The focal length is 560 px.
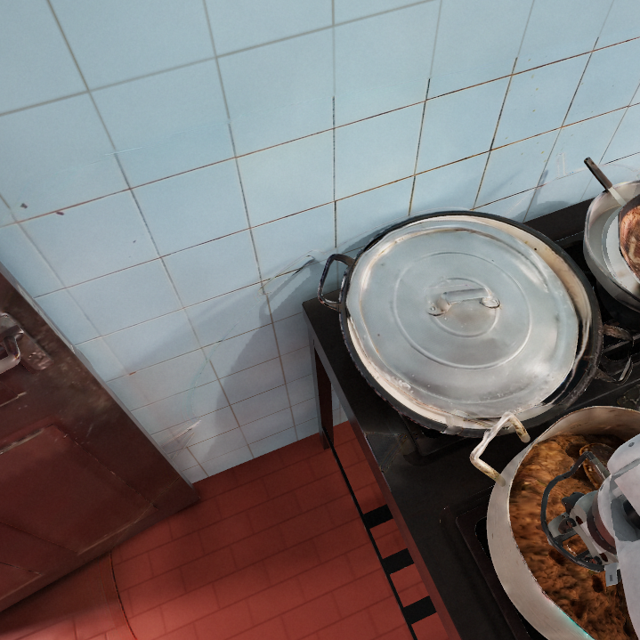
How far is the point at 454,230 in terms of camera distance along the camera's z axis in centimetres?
103.3

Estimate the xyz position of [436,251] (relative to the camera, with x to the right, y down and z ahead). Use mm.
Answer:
(211, -124, 1002)

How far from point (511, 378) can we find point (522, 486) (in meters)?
0.166

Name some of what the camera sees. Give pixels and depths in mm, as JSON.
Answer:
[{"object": "large aluminium lid", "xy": [473, 319], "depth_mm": 927}]

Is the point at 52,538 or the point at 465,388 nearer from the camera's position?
the point at 465,388

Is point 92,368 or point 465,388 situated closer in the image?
point 465,388

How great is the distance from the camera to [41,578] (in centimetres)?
154.0

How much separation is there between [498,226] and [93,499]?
1.101 m

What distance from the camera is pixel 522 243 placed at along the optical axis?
1017 millimetres

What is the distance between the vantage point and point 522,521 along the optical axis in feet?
2.580

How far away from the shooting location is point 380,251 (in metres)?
0.999

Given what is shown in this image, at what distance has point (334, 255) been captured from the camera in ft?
3.220

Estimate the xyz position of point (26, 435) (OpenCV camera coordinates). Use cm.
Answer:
(-52.9, 20.8, 100.8)

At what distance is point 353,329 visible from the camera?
36.35 inches

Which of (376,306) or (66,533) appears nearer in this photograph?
(376,306)

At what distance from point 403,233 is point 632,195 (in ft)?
1.455

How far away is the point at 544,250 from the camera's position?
1011 mm

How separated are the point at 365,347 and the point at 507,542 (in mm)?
348
